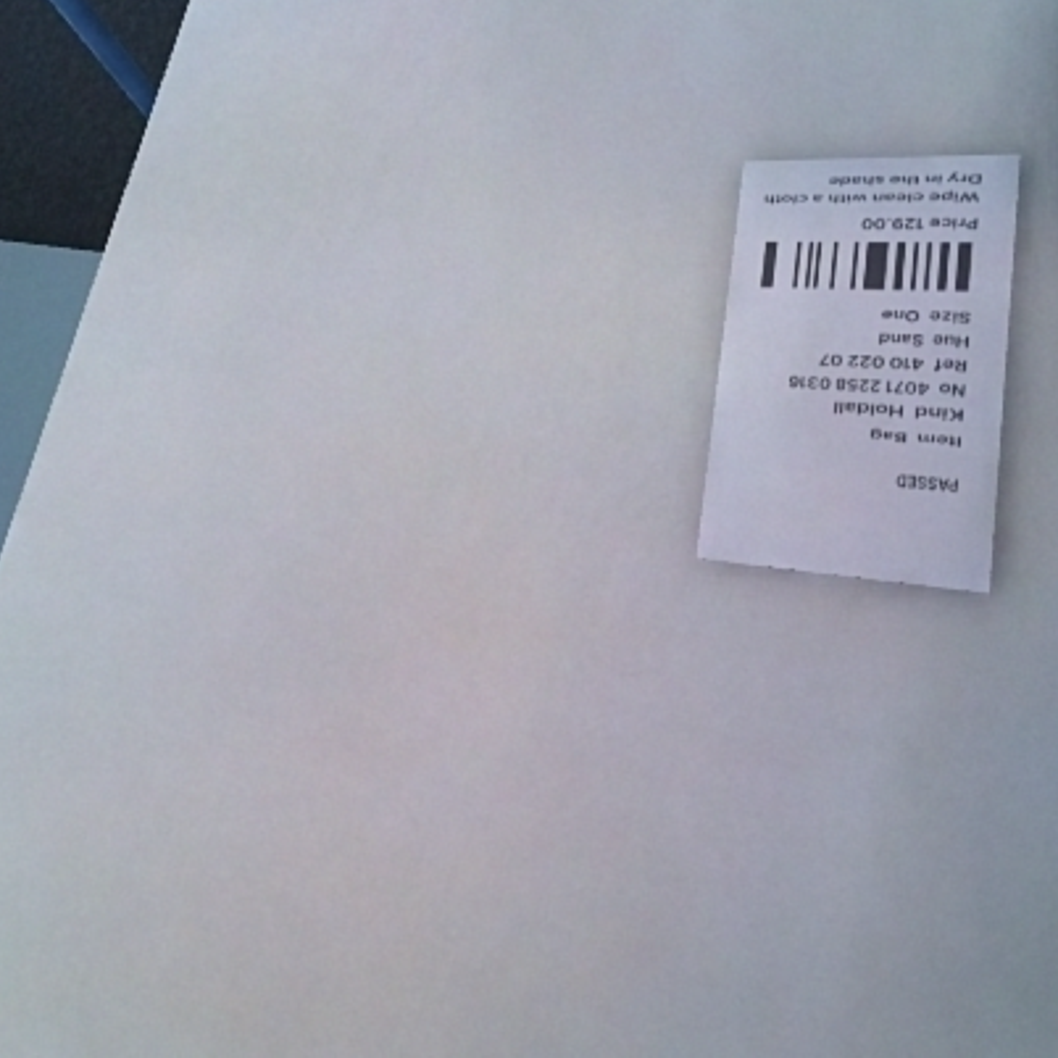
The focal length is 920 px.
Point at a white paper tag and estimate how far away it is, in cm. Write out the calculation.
Pixel: (804, 440)
Edge pixels: (843, 576), (873, 158)
Size in the image = √((873 - 843)² + (576 - 158)²) = 419 px
Physical size ≈ 9.0 cm
Distance from the camera = focal length × physical size / size in the image = 920 × 9.0 / 419 = 19.8 cm
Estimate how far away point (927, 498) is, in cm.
18.0
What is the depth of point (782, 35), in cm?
21.1
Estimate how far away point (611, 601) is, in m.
0.199
